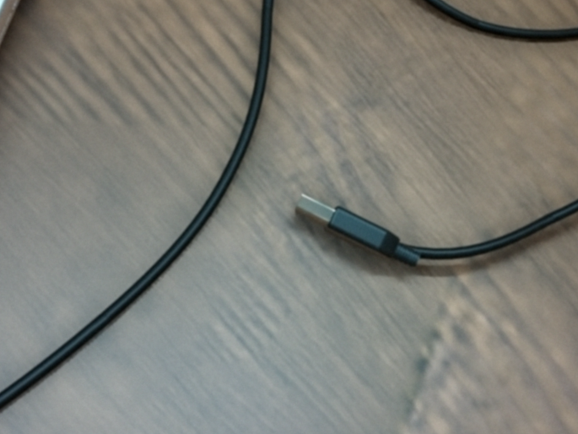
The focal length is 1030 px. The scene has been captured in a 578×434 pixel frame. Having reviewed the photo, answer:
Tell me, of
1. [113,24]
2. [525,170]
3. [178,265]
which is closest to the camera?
[178,265]

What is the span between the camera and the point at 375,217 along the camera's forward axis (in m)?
0.350

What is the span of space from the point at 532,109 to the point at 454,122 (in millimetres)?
35

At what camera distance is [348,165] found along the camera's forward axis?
35.5 centimetres

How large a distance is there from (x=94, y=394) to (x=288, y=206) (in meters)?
0.089

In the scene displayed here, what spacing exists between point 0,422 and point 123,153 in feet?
0.304

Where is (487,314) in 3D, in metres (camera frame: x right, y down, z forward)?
(0.068, 0.033, 0.349)

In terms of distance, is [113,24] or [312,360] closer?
[312,360]

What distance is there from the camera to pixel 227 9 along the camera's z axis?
1.198 feet

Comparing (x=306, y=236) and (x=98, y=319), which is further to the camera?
(x=306, y=236)

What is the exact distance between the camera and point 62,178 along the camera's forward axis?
323 mm

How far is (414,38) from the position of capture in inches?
15.17

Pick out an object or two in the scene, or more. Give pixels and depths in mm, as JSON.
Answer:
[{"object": "black usb plug", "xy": [343, 224], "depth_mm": 328}]

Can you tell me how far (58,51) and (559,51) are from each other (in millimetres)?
193

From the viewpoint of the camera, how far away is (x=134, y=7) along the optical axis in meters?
0.354

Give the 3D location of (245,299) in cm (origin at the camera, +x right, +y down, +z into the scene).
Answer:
(-1.4, 2.6, 32.5)

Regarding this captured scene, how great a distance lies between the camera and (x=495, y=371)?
34.1 centimetres

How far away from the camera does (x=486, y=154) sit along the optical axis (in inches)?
14.75
